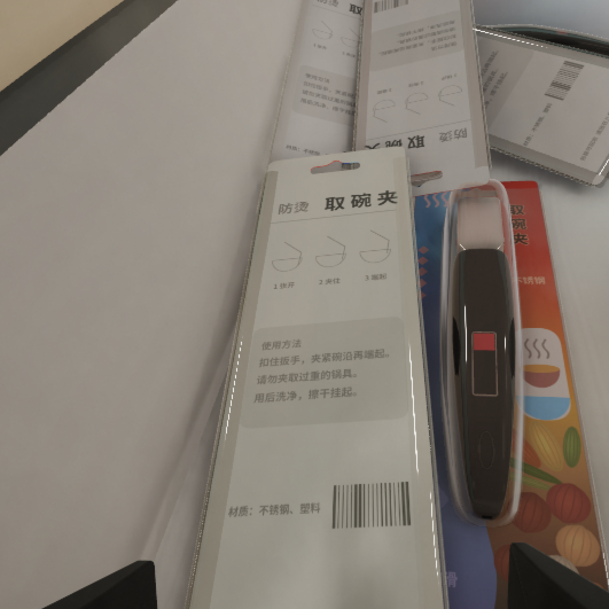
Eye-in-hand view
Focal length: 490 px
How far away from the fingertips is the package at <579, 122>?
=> About 270 mm
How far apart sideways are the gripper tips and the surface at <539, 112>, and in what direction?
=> Right by 107 mm
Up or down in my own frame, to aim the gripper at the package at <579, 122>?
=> Up
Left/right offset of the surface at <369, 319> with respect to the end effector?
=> Right by 6 mm
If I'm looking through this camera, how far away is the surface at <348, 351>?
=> About 178 mm
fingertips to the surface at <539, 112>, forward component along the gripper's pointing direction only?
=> About 221 mm
